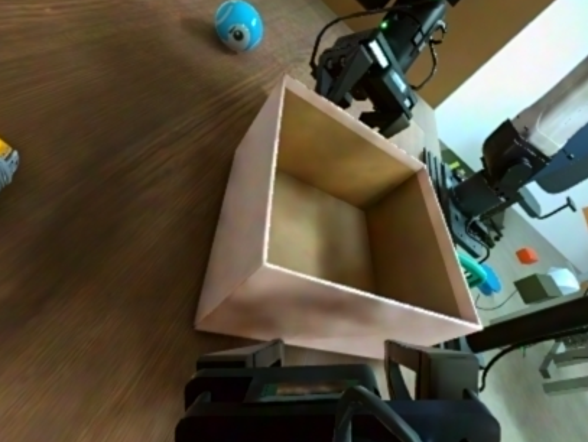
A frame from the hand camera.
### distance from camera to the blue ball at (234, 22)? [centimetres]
Looks like 38.0 centimetres.

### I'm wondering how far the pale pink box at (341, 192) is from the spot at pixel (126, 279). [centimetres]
It's about 23.5 centimetres.

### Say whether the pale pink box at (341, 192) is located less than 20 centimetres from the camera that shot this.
no

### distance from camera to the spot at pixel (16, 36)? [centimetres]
26.0 centimetres or so.

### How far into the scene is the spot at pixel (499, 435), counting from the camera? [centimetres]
The depth is 8.8 centimetres.

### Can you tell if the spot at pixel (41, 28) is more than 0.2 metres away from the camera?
yes

